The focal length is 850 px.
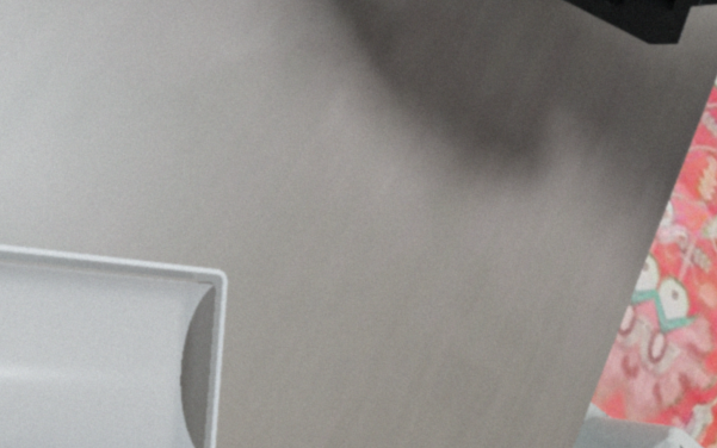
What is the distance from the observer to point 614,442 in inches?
38.93

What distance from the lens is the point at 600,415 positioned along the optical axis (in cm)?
106.2

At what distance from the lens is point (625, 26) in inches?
8.64

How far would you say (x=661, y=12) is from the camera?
206 millimetres

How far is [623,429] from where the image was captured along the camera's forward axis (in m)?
0.997

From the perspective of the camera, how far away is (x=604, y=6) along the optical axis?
0.705 ft

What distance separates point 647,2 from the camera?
0.205m
